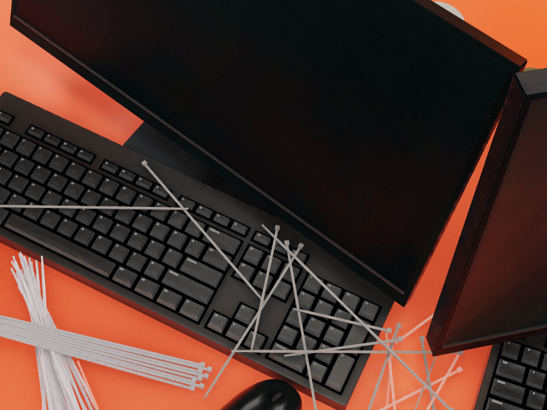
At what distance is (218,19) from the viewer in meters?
1.00

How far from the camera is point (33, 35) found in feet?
3.82

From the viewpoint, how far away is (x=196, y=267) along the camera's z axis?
111.6 centimetres

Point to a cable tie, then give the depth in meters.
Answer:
[73,207], 1.135 meters

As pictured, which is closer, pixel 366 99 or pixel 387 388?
pixel 366 99

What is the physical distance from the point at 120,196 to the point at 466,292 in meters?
0.36

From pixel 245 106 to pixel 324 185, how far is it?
0.10m

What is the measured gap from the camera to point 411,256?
101.5 cm

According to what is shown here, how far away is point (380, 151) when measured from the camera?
973 millimetres

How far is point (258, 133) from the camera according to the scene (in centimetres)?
104.7

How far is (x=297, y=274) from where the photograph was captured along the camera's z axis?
1122mm

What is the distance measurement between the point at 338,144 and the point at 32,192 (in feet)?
1.04

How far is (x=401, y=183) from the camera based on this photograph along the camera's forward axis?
0.98 metres

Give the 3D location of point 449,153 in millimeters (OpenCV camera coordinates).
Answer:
(133, -39, 930)

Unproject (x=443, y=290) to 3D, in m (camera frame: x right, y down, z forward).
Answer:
(0.131, 0.066, 0.959)

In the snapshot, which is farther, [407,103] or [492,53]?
[407,103]

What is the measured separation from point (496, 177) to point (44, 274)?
46.3 centimetres

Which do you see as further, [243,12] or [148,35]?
[148,35]
